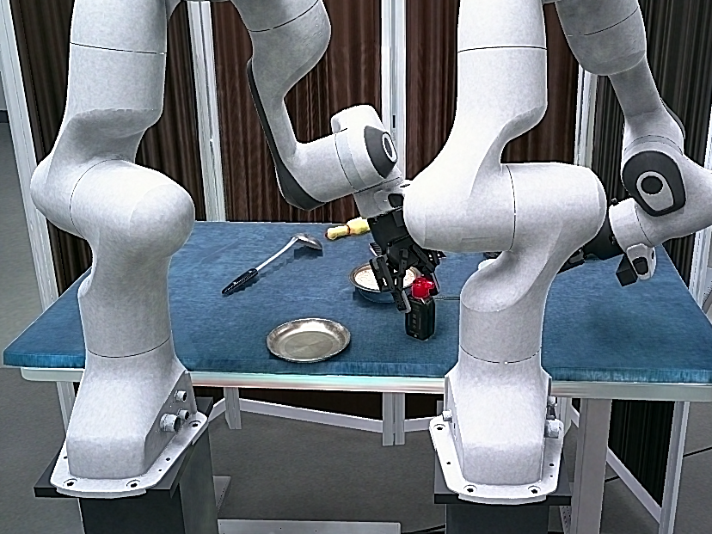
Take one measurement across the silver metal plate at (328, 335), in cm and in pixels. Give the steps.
Real size ≈ 13.8 cm
Edge pixels: (266, 340), (349, 340)
Apparent size = 349 - 266 = 83 px
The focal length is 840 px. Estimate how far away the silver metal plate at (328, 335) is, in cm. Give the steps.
Depth = focal length × real size / apparent size = 840 × 13.8 / 83 = 139.7 cm
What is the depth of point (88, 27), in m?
0.974
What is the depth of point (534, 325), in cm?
107.9
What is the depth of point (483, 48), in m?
1.011
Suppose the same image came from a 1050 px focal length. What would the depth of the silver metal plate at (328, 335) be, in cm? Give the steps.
Depth = focal length × real size / apparent size = 1050 × 13.8 / 83 = 174.6 cm
